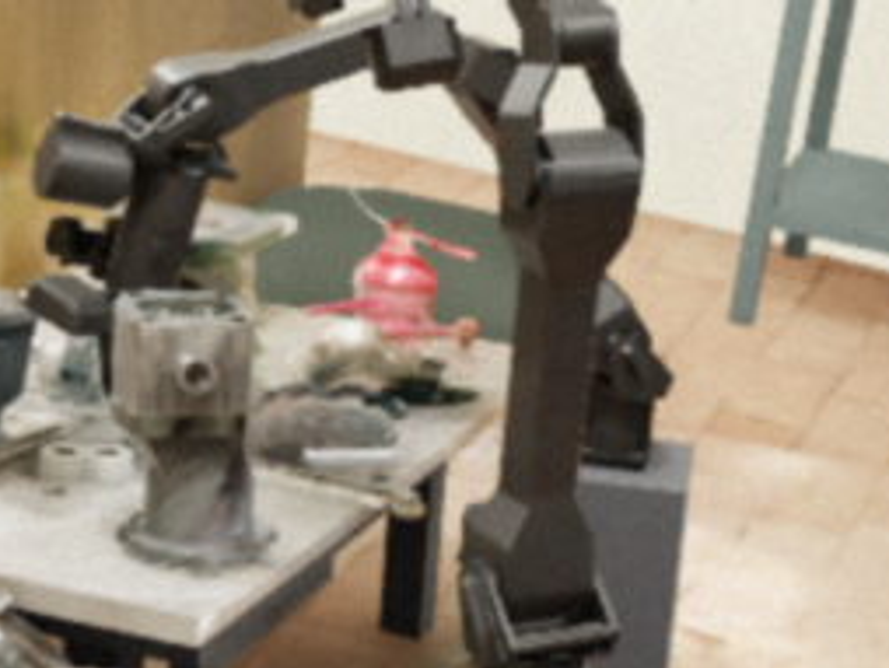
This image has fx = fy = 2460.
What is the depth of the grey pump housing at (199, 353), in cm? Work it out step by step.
Real span ≈ 10.4 cm
Edges: (112, 353), (254, 353)
Span in the image = 254 - 112 = 142 px
Depth = focal length · real span / span in the image = 2460 · 10.4 / 142 = 180.2 cm
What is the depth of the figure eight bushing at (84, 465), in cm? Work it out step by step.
Real span ≈ 7.6 cm
Edges: (38, 465), (133, 465)
Span in the image = 133 - 38 = 95 px
Depth = focal length · real span / span in the image = 2460 · 7.6 / 95 = 196.8 cm
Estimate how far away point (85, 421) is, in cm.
209.1
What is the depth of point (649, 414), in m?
2.14
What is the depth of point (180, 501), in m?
1.83
